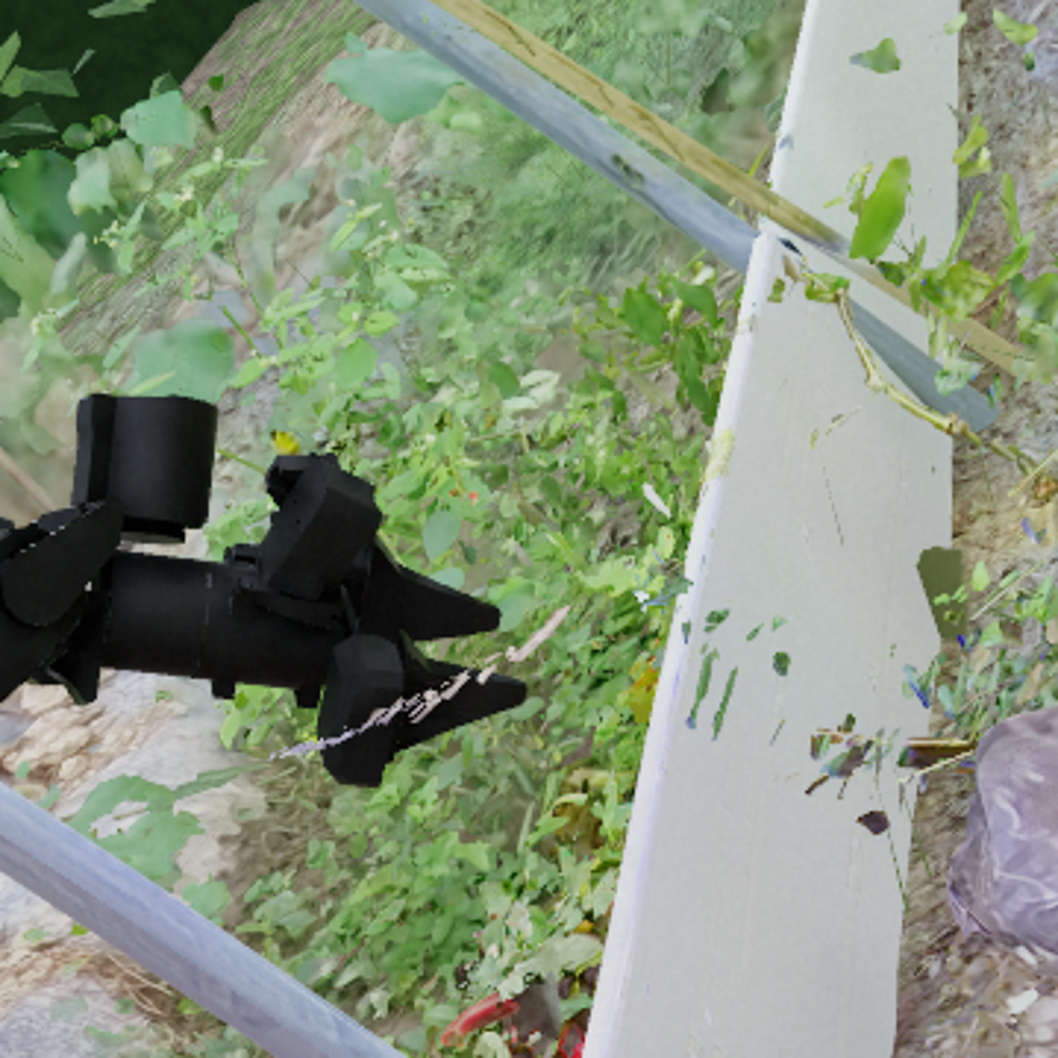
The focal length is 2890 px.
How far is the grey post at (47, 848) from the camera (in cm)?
117.2
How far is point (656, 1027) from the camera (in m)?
1.315
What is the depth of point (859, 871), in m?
1.580
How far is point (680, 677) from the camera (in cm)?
154.3
